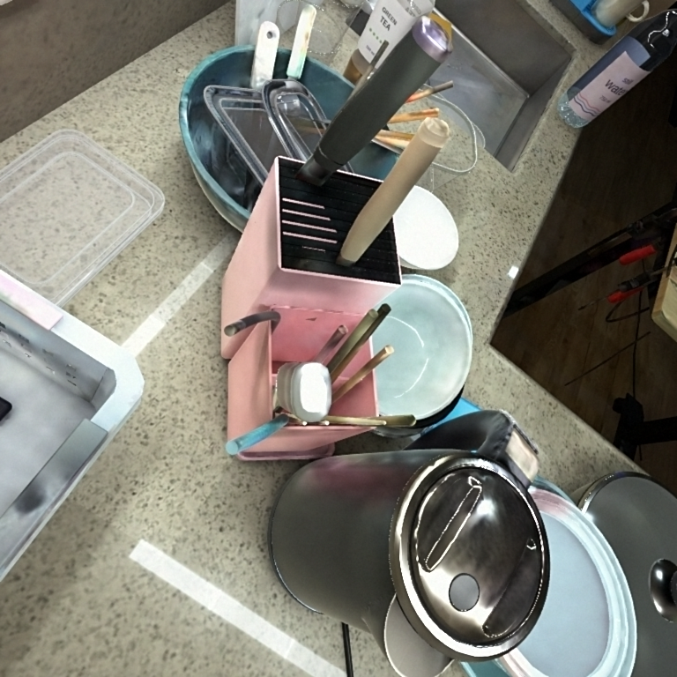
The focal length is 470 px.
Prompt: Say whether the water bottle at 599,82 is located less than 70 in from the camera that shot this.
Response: Yep

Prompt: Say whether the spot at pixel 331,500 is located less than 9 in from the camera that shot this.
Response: Nope

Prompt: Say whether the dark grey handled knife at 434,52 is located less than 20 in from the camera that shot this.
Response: Yep

